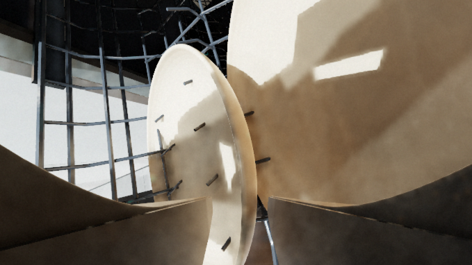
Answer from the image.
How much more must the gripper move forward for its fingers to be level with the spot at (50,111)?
18.6 centimeters

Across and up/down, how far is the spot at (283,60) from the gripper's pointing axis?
3.2 centimeters right / 7.5 centimeters up

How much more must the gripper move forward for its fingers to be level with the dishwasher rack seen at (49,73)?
13.4 centimeters

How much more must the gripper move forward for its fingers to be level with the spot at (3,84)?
13.1 centimeters

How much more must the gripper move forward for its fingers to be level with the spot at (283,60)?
5.8 centimeters

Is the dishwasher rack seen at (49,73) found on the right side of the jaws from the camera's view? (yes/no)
no

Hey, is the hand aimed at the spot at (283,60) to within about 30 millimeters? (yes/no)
no

